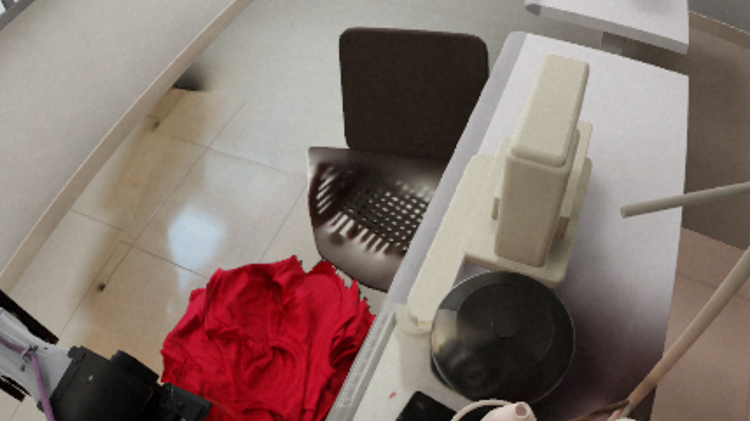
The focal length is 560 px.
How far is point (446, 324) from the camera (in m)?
0.904
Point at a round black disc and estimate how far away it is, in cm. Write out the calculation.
Position in the image: (514, 362)
Endpoints: (431, 335), (575, 339)
Size in pixels = sqrt((575 - 431)**2 + (339 - 335)**2) = 144 px
Actual size ~ 23.7 cm
Depth = focal length * actual size / size in pixels = 560 * 23.7 / 144 = 92.2 cm
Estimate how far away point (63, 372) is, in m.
0.409
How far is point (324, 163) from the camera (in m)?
1.620
